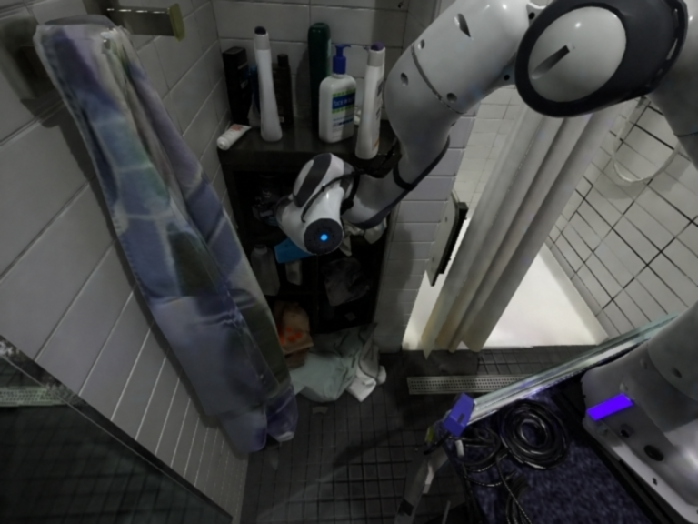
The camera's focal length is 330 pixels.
Between the pale cloth at pixel 322,363 and the white pump bottle at pixel 344,92, the nearer to the camera turns out to be the white pump bottle.
Along the camera's viewing axis, the spot at 673,93 is 0.30 m out.
Of the spot at 568,287 and the spot at 19,163, the camera is farther from the spot at 568,287.
The direct distance between the white pump bottle at pixel 344,92 and the pale cloth at pixel 322,363 works out to 0.93 m.
Seen from the camera, the spot at 672,310 lies at a depth of 1.22 m.
The distance between the lens and the spot at 277,231 is 1.02 m.
